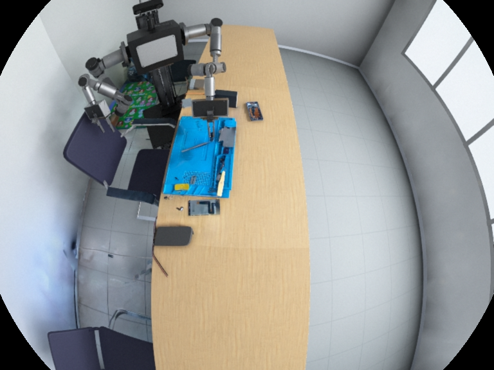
**Distance between the metal shield plate at (228, 135) and the dark grey rounded slab at (185, 234) please
In cm, please.**
51.4 centimeters

**Tell me which of the opened phone chassis and the dark grey rounded slab is more distant from the lens.**
The opened phone chassis

**Tell me the width of the dark grey rounded slab in the real world. In cm, please.**
7.8 centimeters

**Range to the metal shield plate at (228, 135), in cm?**
90.1 centimeters

**From the camera, how far is the blue silicone repair mat at (195, 166), in cm?**
83.3 centimeters

